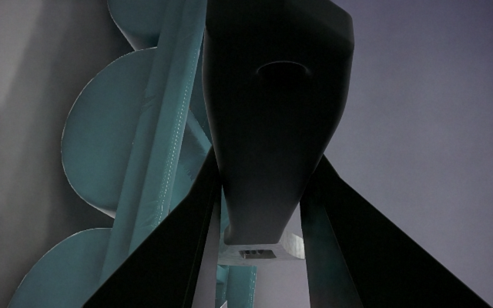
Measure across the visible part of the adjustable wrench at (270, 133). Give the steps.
Physical size ≈ 2.4 cm
Opposite edges: (211, 133), (334, 133)
Size in pixels = 334 - 211 = 123 px
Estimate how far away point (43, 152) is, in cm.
25.2
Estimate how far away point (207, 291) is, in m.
0.090
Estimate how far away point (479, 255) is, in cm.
46.4
